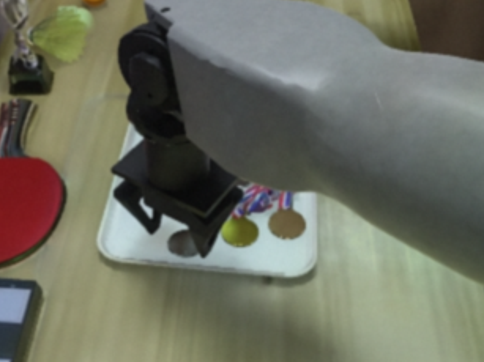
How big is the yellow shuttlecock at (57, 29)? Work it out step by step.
Physical size: about 7.0 cm
Opposite edges: (41, 20), (85, 45)
Size in pixels = sqrt((85 - 41)^2 + (45 - 20)^2) = 51 px
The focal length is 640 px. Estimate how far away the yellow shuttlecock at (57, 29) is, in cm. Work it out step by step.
Distance from the camera = focal length * physical size / size in pixels = 640 * 7.0 / 51 = 87.8 cm
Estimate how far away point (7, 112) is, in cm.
82.1
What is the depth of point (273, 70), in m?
0.361
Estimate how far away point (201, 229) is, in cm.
56.0
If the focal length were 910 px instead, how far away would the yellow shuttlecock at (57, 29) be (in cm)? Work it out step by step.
Distance from the camera = focal length * physical size / size in pixels = 910 * 7.0 / 51 = 124.9 cm
